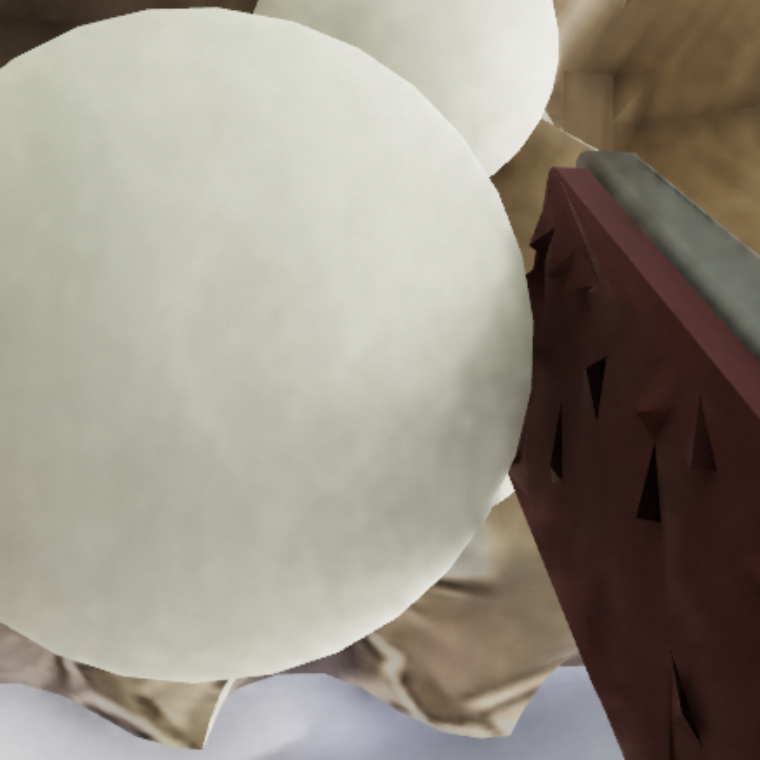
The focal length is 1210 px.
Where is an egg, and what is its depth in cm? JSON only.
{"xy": [155, 453], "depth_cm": 5.6}
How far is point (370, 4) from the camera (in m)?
0.15
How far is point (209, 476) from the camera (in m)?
0.06
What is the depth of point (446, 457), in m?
0.06
